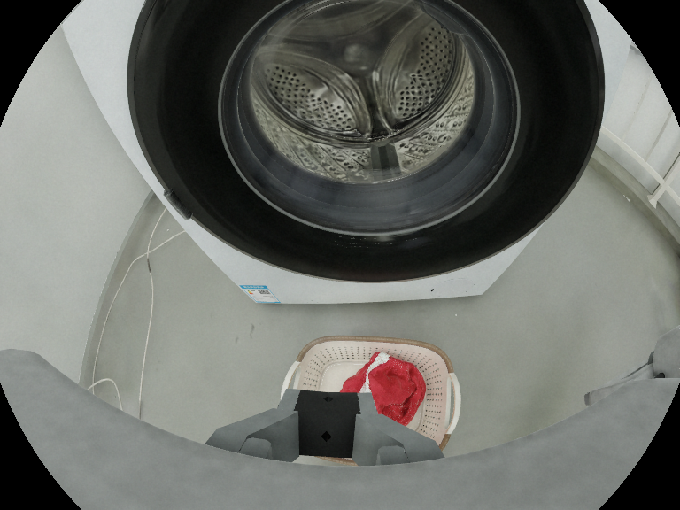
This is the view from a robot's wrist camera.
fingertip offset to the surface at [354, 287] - Right: 3.8 centimetres; up: 1.9 centimetres; forward: 43.9 centimetres.
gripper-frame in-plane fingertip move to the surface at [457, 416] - Right: 20.3 centimetres; down: 19.8 centimetres.
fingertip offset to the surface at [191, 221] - Left: 22.0 centimetres; up: 12.3 centimetres; forward: 24.8 centimetres.
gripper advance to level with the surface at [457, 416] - 26.1 centimetres.
